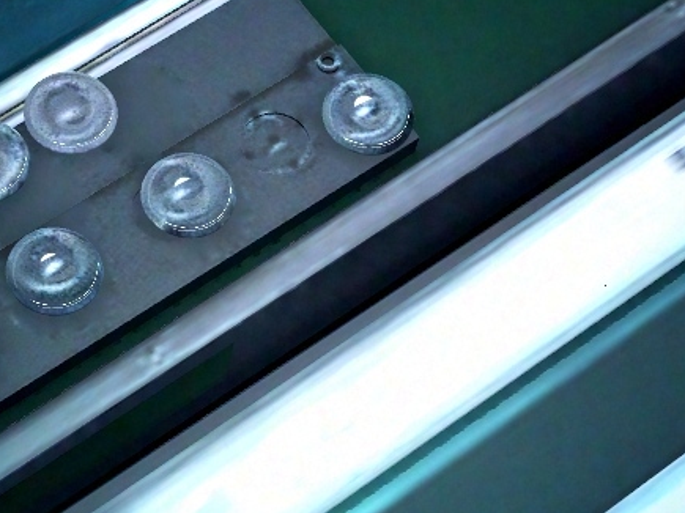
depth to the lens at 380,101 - 109.9 centimeters.
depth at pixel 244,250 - 107.2 centimeters.
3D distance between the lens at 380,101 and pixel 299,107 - 3.3 centimeters.
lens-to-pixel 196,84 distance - 110.3 centimeters.
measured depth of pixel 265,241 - 107.9 centimeters.
